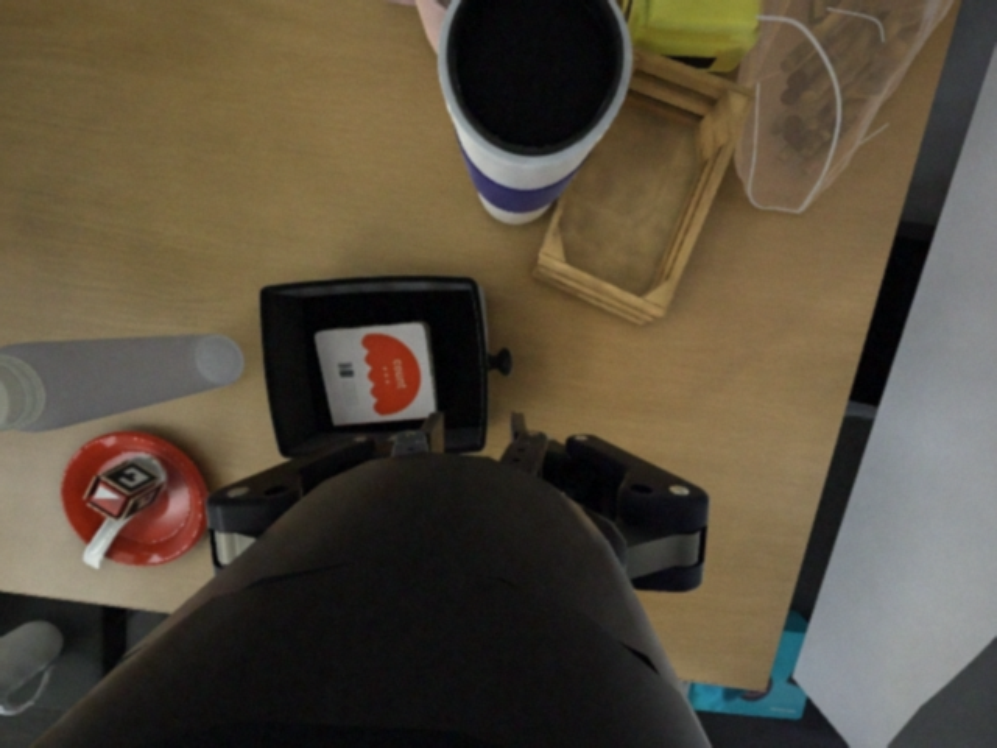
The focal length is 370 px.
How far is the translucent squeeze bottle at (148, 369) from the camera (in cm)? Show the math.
Real span ~ 14.1 cm
Endpoints: (43, 385), (243, 356)
Apparent span = sqrt((243 - 43)**2 + (385 - 356)**2) = 202 px
Depth = focal length * real span / apparent span = 370 * 14.1 / 202 = 25.8 cm
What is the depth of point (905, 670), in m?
0.33
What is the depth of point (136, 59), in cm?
31.6
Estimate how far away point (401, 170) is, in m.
0.33
